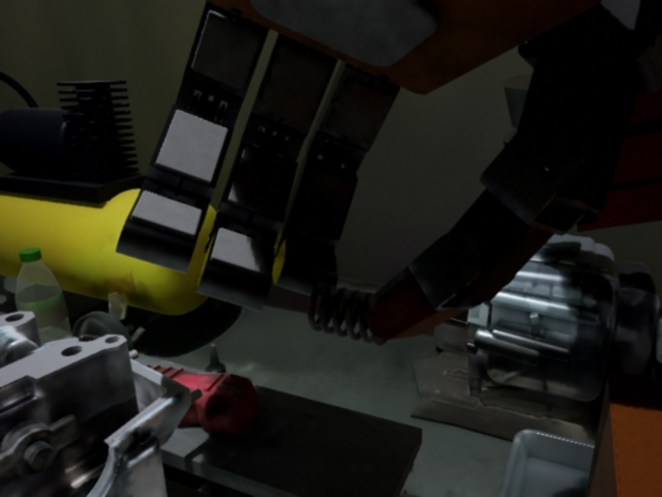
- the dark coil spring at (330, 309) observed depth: 25.3 centimetres.
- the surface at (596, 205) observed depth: 17.6 centimetres.
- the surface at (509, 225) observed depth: 17.6 centimetres.
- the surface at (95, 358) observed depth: 22.0 centimetres.
